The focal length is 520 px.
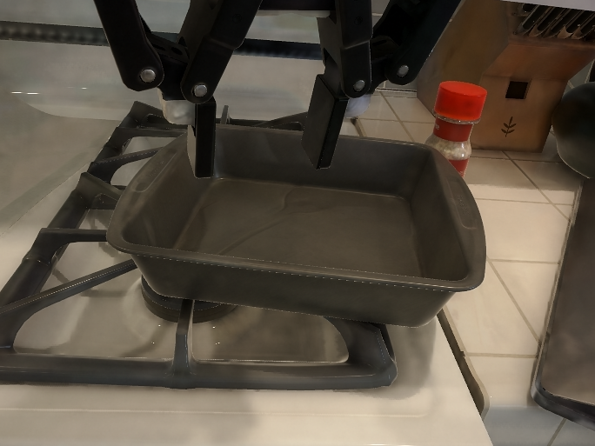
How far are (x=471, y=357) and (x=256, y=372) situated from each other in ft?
0.467

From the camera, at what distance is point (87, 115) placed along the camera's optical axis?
2.267 ft

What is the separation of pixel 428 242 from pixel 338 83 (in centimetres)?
19.8

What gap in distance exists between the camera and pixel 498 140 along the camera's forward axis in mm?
654

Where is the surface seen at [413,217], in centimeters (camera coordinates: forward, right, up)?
(43.4, 9.7, 0.4)

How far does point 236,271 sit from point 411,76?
148mm

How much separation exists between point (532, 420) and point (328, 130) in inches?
8.95

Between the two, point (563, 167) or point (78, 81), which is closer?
point (563, 167)

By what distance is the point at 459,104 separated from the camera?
1.518ft

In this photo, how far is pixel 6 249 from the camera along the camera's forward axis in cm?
41.0

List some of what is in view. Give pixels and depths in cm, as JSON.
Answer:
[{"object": "burner grate", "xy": [367, 342], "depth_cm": 31.7}, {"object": "dark grey baking tray", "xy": [398, 267], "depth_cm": 37.2}]

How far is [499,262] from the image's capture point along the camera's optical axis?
441 mm

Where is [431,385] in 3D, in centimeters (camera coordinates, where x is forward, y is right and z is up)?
(31.8, 8.3, -10.0)

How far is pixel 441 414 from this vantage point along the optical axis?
29.7 centimetres

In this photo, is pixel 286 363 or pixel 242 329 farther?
pixel 242 329

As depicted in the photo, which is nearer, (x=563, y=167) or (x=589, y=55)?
(x=589, y=55)

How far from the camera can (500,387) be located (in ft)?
1.041

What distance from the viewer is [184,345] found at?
0.300 m
